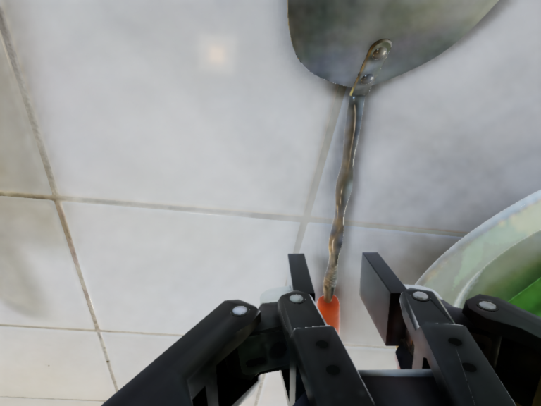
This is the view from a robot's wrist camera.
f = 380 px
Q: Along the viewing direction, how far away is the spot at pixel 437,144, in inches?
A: Approximately 5.9 in.
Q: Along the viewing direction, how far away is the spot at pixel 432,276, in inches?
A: Approximately 6.4 in.
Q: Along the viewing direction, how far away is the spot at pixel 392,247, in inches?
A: Approximately 7.4 in.
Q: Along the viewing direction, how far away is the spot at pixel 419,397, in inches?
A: Approximately 3.3 in.
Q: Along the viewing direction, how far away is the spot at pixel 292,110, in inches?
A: Approximately 5.5 in.
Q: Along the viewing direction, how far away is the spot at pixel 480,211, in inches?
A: Approximately 6.8 in.
